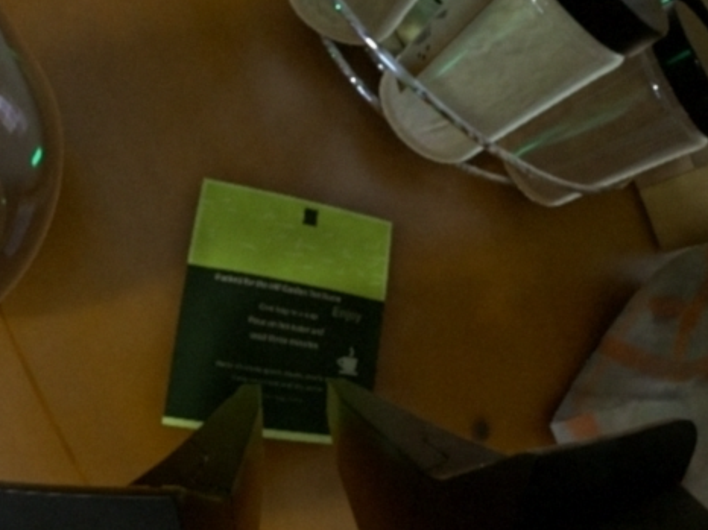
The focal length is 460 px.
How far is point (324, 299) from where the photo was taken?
0.141m

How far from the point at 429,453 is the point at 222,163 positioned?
0.113 meters

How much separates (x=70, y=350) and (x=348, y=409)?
0.278ft

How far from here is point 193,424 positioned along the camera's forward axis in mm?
119

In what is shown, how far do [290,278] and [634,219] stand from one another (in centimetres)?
20.8

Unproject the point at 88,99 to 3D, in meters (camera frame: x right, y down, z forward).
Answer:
(-0.085, -0.058, 0.128)

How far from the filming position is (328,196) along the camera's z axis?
155 mm

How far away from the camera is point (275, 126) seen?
0.499ft

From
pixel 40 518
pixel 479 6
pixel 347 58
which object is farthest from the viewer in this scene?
pixel 347 58

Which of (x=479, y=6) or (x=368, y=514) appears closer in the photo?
(x=368, y=514)

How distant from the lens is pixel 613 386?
0.544 feet

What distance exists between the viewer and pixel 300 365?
134mm

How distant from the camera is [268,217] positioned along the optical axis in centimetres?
14.0

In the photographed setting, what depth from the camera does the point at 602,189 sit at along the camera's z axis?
0.150 m

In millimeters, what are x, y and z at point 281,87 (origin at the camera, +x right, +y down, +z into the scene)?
(-24, -65, 156)

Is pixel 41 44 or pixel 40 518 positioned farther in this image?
pixel 41 44

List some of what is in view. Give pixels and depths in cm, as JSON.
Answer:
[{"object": "wire spice rack", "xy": [404, 35], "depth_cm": 17.5}]

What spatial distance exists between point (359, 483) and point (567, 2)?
11.0cm
